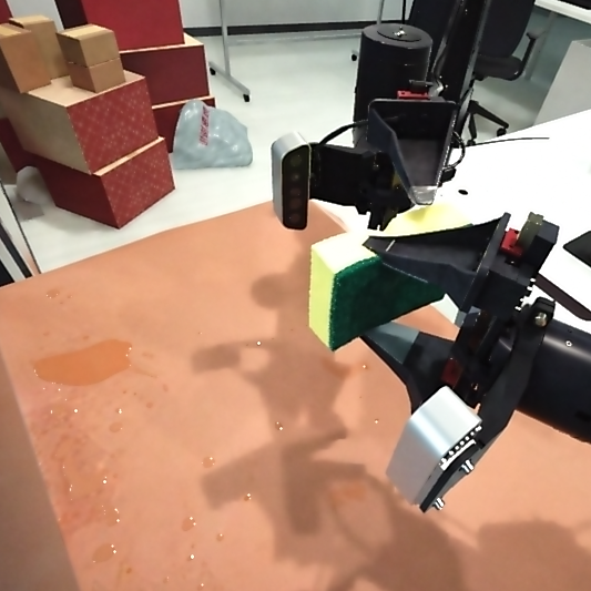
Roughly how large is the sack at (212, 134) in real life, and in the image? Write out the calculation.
Actual size ≈ 34.7 cm
Edges: (175, 134), (247, 134)
Size in pixels = 247 − 175 = 72 px
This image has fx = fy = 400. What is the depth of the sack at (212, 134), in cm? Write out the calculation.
Distance = focal length × actual size / size in pixels = 400 × 34.7 / 72 = 192.8 cm
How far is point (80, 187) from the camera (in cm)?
150.0
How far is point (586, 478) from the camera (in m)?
0.412
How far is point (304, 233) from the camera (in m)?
0.625
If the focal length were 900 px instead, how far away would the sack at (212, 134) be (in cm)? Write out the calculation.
Distance = focal length × actual size / size in pixels = 900 × 34.7 / 72 = 433.8 cm
